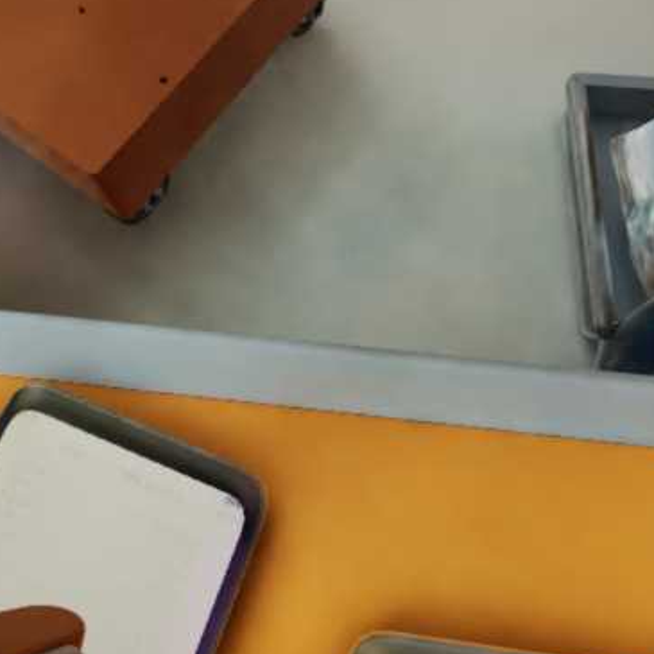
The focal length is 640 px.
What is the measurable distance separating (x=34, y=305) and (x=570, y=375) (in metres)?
1.044

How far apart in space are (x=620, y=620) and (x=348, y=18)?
1242 mm

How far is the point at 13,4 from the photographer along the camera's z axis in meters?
0.833

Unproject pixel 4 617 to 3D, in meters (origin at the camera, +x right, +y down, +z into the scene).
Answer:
(-0.063, 0.056, 0.127)

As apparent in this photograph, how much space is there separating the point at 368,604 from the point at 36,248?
1072 mm

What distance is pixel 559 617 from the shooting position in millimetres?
182

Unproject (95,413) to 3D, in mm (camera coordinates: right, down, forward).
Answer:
(-66, 24, 180)

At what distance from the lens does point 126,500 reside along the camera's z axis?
0.573 feet

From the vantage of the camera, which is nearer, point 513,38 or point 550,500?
point 550,500

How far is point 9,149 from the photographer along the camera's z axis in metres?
1.131

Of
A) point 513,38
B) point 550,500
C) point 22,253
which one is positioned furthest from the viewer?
point 513,38

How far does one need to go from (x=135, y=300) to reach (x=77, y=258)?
0.437ft

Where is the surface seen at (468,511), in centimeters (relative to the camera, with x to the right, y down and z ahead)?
(3.8, 4.9, 18.7)

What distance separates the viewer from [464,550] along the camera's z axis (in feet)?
0.605

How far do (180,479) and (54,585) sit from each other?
0.041m

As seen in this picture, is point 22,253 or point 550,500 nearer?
point 550,500

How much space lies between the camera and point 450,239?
111.1 centimetres

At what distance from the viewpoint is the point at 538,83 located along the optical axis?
1.187 m

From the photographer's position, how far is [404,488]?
0.187 metres

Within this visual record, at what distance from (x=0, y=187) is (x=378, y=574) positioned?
3.818 feet

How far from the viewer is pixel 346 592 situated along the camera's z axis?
0.181 metres

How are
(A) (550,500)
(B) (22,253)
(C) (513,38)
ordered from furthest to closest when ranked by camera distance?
1. (C) (513,38)
2. (B) (22,253)
3. (A) (550,500)
